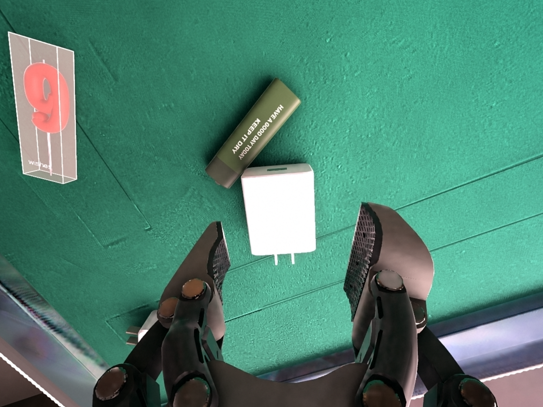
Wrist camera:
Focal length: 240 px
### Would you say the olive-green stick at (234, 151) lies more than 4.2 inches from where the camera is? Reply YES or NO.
YES

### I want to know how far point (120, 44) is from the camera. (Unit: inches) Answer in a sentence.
The distance from the camera to point (120, 44) is 6.3 inches.

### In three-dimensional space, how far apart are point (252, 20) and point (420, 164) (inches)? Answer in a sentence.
The vector from point (252, 20) to point (420, 164) has a length of 6.0 inches.

